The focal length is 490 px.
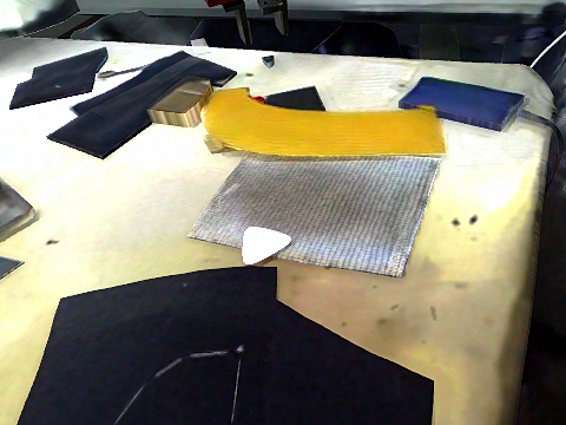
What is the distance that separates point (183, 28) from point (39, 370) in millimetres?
1439

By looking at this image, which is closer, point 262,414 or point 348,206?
point 262,414

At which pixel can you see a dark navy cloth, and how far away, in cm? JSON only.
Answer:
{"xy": [98, 124], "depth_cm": 67.4}

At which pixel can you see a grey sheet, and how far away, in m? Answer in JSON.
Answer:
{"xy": [263, 189], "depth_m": 0.517}

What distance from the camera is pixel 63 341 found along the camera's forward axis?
16.20 inches

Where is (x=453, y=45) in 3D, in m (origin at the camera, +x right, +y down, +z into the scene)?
(0.504, -0.494, 1.429)

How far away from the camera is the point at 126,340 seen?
0.401m

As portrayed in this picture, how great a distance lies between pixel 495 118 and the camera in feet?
1.737

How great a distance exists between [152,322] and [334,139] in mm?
276

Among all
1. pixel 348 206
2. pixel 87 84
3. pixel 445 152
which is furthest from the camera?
pixel 87 84

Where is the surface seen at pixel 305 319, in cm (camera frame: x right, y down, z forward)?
(1.8, 8.4, 38.5)

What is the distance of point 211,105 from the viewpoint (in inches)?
25.54

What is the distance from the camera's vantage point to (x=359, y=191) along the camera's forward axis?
488 millimetres

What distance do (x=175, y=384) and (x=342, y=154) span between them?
0.943 ft

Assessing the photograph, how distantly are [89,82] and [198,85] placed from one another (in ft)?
0.716

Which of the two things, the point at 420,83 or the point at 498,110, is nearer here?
the point at 498,110

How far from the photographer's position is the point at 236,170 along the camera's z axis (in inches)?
21.67

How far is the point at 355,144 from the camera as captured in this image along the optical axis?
0.538 metres

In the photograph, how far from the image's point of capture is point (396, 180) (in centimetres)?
49.2
